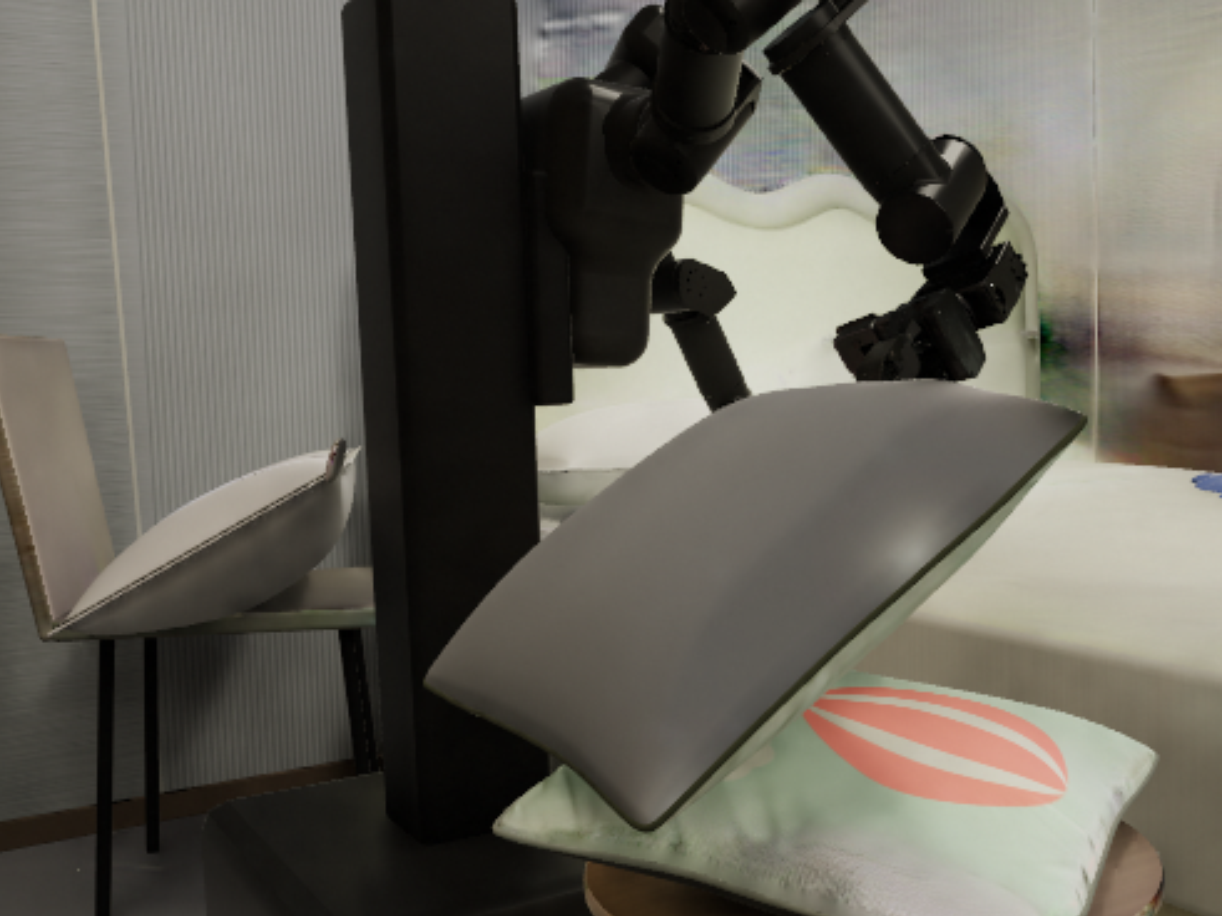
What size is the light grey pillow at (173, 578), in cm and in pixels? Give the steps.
Real size ≈ 42.9 cm
Edges: (70, 630), (353, 488)
Apparent size = √((353 - 70)² + (630 - 488)²) = 317 px
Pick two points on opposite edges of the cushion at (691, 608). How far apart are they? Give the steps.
Real size ≈ 38.2 cm
Edges: (540, 746), (943, 381)
Apparent size = √((943 - 540)² + (746 - 381)²) = 544 px
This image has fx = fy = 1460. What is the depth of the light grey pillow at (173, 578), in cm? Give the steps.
Distance = focal length · real size / apparent size = 1460 · 42.9 / 317 = 197.6 cm
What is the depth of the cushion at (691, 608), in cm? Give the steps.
Distance = focal length · real size / apparent size = 1460 · 38.2 / 544 = 102.5 cm
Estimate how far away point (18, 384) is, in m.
2.15
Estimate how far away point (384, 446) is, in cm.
167.8
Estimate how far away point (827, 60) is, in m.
1.29
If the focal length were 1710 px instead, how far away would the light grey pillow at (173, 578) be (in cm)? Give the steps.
Distance = focal length · real size / apparent size = 1710 · 42.9 / 317 = 231.4 cm
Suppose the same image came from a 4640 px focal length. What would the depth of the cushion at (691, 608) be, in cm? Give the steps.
Distance = focal length · real size / apparent size = 4640 · 38.2 / 544 = 325.8 cm
